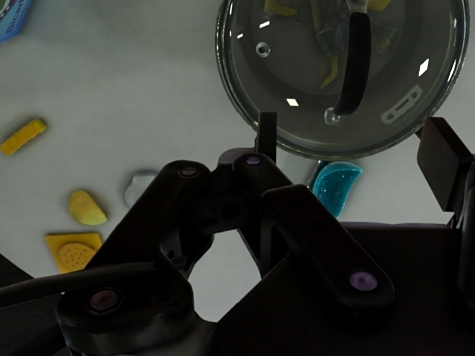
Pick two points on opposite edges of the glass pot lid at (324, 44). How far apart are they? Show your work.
Real span ≈ 16.8 cm
Opposite edges: (222, 44), (464, 44)
Apparent span = 464 − 222 = 242 px
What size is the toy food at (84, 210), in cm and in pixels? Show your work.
Real span ≈ 4.6 cm
Opposite edges: (71, 194), (95, 225)
Apparent span = √((95 − 71)² + (225 − 194)²) = 39 px
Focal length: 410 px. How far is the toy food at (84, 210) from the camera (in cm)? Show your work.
Depth = focal length × real span ÷ apparent span = 410 × 4.6 ÷ 39 = 48.4 cm
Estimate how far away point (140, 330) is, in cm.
7.5
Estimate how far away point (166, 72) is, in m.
0.389
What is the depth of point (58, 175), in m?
0.446
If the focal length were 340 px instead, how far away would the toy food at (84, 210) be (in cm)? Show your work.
Depth = focal length × real span ÷ apparent span = 340 × 4.6 ÷ 39 = 40.1 cm
